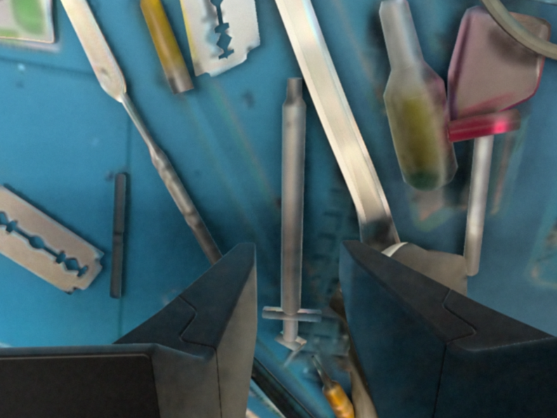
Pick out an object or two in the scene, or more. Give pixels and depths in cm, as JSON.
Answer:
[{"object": "syringe", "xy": [288, 279], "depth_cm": 14.3}, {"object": "long flat strip", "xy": [330, 113], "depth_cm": 12.2}, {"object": "small translucent bottle", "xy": [418, 115], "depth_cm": 11.7}, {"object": "razor blade", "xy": [34, 220], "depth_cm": 13.7}]

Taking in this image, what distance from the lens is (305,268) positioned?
15.0 centimetres

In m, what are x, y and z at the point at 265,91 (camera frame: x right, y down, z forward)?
(-0.004, -0.033, 0.126)

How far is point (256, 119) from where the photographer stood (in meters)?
0.129

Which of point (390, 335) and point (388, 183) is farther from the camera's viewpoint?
point (388, 183)

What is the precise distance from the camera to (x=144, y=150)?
0.132 metres

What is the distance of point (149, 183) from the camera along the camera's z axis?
0.136 meters

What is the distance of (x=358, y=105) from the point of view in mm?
129

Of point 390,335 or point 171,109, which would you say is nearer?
point 390,335

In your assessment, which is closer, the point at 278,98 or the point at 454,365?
the point at 454,365

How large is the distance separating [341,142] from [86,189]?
0.079 meters

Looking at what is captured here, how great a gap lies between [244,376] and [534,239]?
0.373ft

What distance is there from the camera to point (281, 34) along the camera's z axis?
120mm

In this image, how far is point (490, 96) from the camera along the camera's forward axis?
0.124 metres

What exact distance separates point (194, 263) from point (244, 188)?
0.106 feet

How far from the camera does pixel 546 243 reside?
0.149 meters

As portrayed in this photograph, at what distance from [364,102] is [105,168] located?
8.0cm

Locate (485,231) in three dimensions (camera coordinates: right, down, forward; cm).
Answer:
(6.7, 0.7, 14.7)
